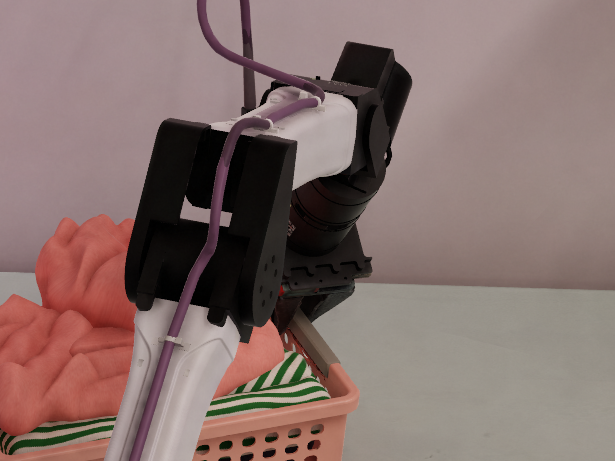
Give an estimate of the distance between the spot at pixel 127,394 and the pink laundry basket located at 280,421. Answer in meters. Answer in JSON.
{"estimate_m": 0.33}
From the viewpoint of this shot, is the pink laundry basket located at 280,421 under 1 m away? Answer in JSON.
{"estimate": false}
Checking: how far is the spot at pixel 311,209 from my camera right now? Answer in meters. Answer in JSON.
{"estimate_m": 3.00}
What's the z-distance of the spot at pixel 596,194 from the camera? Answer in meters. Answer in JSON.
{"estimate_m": 3.36}
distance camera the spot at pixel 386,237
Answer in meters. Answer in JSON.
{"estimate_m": 3.37}
